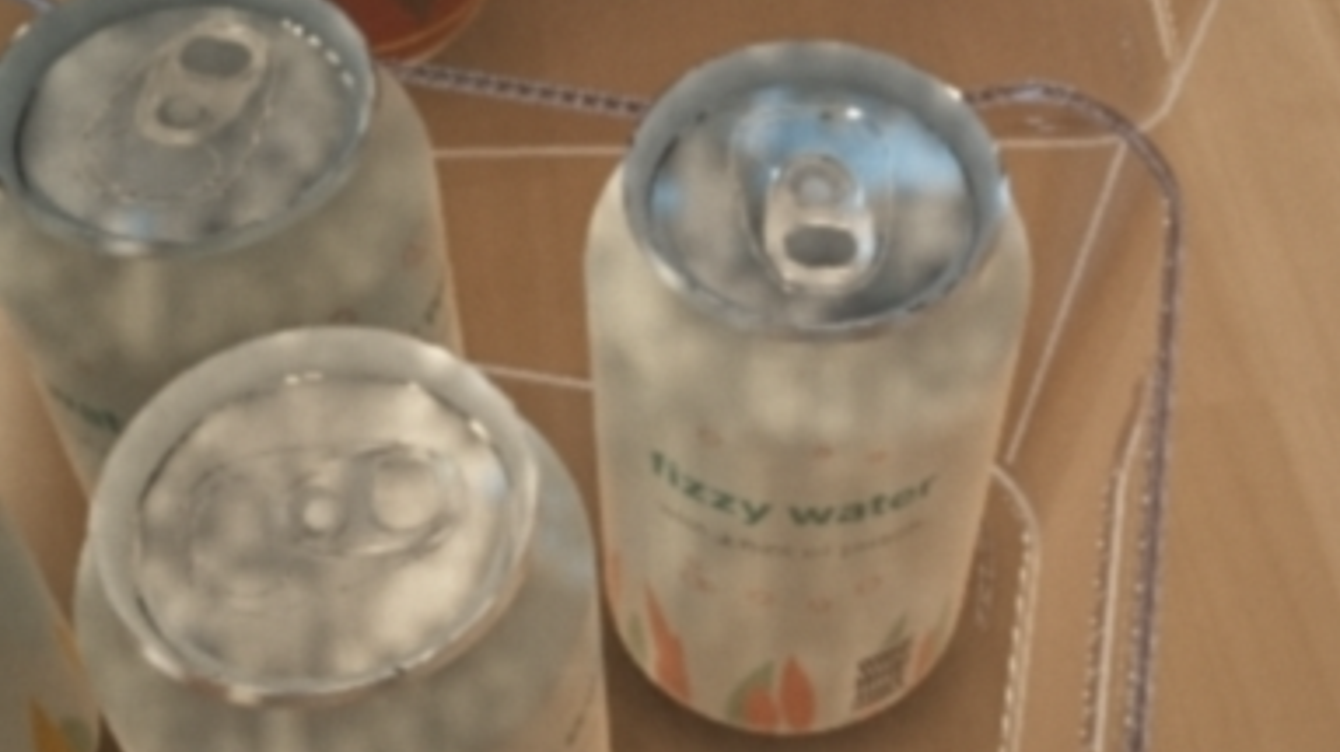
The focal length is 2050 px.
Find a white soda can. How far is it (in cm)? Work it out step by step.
Location: (337, 718)
Edges: (84, 666), (597, 626)
Size in pixels = sqrt((597 - 84)^2 + (666 - 626)^2) = 515 px
Physical size ≈ 6.3 cm
Distance = focal length * physical size / size in pixels = 2050 * 6.3 / 515 = 25.1 cm
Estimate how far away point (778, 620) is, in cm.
32.6
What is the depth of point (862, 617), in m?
0.329
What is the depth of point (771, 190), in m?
0.289
